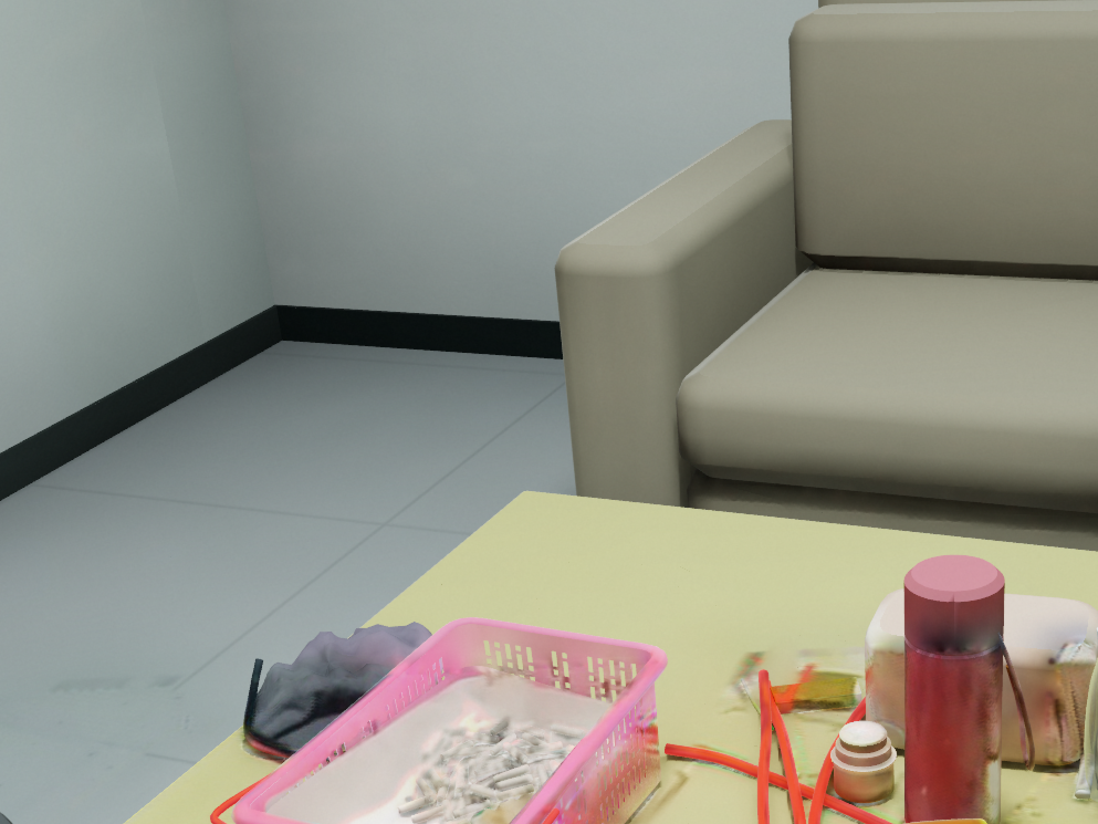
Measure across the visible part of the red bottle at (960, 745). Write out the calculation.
Real span ≈ 7.1 cm
Endpoints: (904, 744), (1001, 746)
Apparent span = √((1001 − 904)² + (746 − 744)²) = 97 px
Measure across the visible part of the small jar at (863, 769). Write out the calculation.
Real span ≈ 4.6 cm
Endpoints: (833, 770), (893, 769)
Apparent span = √((893 − 833)² + (770 − 769)²) = 60 px
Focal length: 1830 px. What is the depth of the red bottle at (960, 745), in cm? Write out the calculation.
Distance = focal length × real span / apparent span = 1830 × 7.1 / 97 = 133.9 cm
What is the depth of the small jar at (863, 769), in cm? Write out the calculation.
Distance = focal length × real span / apparent span = 1830 × 4.6 / 60 = 140.3 cm
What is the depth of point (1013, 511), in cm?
242.9
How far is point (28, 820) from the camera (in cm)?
245.2
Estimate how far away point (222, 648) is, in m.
2.863
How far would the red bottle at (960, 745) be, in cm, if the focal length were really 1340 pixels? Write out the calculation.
Distance = focal length × real span / apparent span = 1340 × 7.1 / 97 = 98.1 cm
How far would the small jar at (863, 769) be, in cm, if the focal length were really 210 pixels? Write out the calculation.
Distance = focal length × real span / apparent span = 210 × 4.6 / 60 = 16.1 cm
